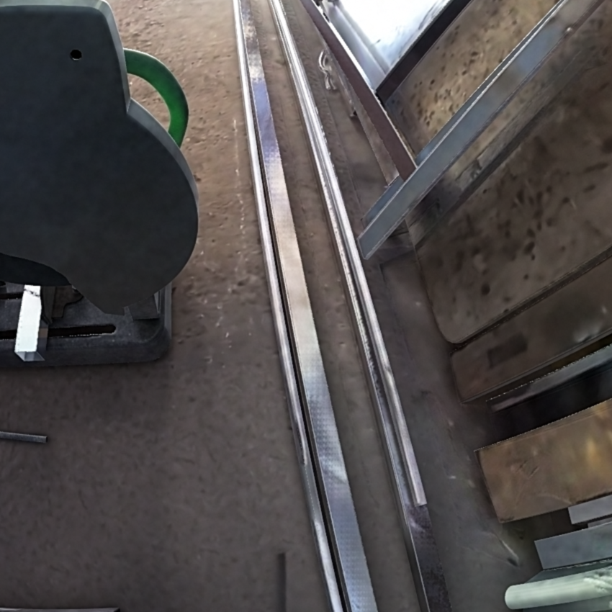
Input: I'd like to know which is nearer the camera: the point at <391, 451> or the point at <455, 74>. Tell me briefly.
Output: That would be the point at <391, 451>.
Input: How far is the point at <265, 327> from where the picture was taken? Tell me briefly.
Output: I'd say 78.2 cm.
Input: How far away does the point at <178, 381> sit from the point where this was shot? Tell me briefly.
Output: Depth: 71.3 cm.
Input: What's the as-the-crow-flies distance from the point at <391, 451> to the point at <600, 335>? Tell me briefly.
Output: Roughly 36.1 cm.
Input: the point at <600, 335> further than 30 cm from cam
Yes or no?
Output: Yes.
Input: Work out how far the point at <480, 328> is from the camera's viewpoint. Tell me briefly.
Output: Roughly 73.1 cm from the viewpoint.
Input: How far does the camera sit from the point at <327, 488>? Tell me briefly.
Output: Close to 63.0 cm.
